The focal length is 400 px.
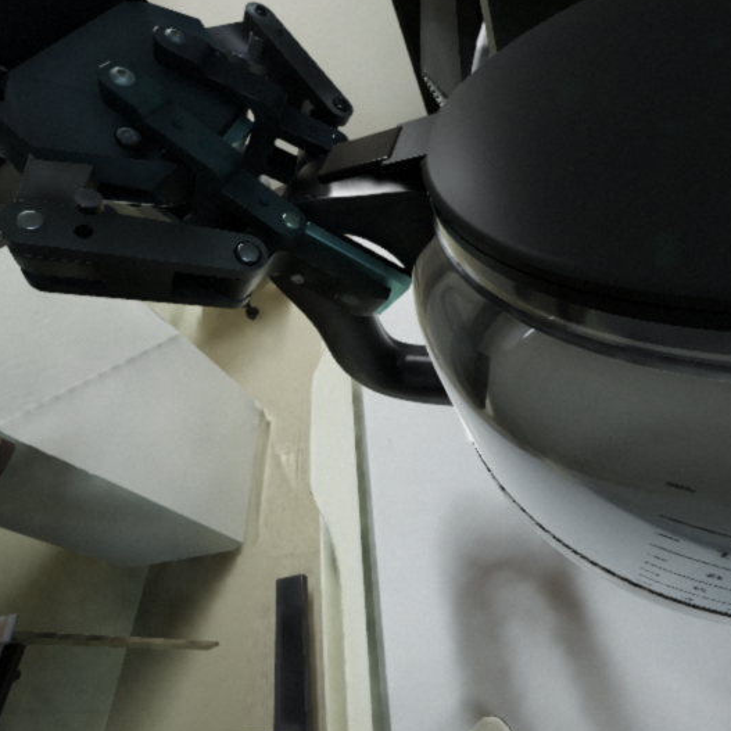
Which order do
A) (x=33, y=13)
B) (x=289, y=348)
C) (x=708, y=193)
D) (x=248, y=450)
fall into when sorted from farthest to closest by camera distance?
(x=289, y=348) > (x=248, y=450) > (x=33, y=13) > (x=708, y=193)

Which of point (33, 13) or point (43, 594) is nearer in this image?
point (33, 13)

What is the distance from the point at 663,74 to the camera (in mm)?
74

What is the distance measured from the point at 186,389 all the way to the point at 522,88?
1.227m

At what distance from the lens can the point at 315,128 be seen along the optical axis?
12.5 centimetres

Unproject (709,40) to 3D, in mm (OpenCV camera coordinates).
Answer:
(66, -63, 73)

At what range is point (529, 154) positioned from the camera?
7.7 cm

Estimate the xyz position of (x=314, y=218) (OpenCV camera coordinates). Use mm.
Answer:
(-17, -46, 115)

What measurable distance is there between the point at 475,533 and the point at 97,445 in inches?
35.31

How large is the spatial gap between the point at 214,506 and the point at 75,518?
34.0cm

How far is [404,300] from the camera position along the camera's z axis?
0.374 m

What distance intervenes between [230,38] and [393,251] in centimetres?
10.6

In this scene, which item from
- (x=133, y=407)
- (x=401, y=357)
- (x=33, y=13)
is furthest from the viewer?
(x=133, y=407)

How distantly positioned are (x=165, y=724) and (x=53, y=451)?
780 mm

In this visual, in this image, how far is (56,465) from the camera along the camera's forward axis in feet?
2.604

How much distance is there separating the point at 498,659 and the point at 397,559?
0.211 feet

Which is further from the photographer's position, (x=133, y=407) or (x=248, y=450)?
(x=248, y=450)

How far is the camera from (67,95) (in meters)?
0.088

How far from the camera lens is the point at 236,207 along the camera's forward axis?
10.5 centimetres

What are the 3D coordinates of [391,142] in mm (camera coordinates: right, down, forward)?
(7, -63, 102)

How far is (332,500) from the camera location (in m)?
0.299

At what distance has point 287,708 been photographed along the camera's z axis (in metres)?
0.954

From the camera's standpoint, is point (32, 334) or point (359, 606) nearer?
point (359, 606)
